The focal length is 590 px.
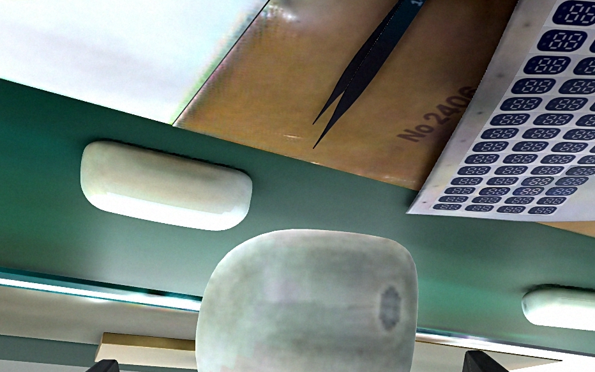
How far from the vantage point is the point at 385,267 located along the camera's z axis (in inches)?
3.85

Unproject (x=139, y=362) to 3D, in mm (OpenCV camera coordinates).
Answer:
(-258, 287, 969)

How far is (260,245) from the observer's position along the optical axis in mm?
103

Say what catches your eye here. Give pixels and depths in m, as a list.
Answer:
- black tweezers [384, 37]: 0.254 m
- white rounded bar [557, 314]: 0.596 m

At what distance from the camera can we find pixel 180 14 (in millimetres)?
258

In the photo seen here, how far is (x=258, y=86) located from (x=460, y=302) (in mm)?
468

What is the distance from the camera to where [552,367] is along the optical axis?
3.454ft

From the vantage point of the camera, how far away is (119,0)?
252 mm

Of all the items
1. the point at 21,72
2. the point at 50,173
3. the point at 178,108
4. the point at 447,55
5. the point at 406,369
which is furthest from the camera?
the point at 50,173

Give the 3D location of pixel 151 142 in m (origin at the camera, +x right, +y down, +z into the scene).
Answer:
(-0.089, -0.027, 0.362)

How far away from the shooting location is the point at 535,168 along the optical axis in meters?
0.365

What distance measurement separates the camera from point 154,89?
1.015ft

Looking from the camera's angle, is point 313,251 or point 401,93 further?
point 401,93

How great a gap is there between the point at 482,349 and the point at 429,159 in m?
0.640

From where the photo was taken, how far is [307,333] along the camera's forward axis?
92 millimetres

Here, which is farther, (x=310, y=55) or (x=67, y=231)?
(x=67, y=231)

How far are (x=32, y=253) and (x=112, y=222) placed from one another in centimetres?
12.6

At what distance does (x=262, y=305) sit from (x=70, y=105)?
0.885ft
